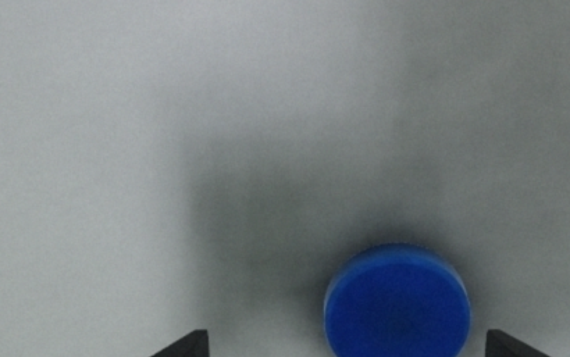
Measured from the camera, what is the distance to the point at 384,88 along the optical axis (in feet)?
0.62

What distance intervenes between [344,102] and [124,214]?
2.41 inches

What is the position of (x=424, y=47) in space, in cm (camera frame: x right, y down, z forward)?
(3.2, -3.0, 18.6)

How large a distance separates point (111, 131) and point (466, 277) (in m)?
0.10

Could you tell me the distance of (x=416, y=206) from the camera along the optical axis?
0.20 metres

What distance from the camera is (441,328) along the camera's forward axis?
20.3cm

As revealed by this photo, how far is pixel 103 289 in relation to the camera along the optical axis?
0.21 m

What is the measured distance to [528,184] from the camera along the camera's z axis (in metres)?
0.20

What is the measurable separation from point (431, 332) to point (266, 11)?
0.09m

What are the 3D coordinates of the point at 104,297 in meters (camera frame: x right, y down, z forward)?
(-0.046, 0.031, 0.214)

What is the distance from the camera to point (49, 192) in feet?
0.67

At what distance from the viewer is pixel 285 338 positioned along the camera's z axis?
0.22 m

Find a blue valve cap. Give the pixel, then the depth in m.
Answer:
[399,286], 0.199 m

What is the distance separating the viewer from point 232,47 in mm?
188

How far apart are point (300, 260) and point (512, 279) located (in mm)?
54

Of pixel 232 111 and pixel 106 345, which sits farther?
pixel 106 345

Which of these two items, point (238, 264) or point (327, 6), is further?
point (238, 264)
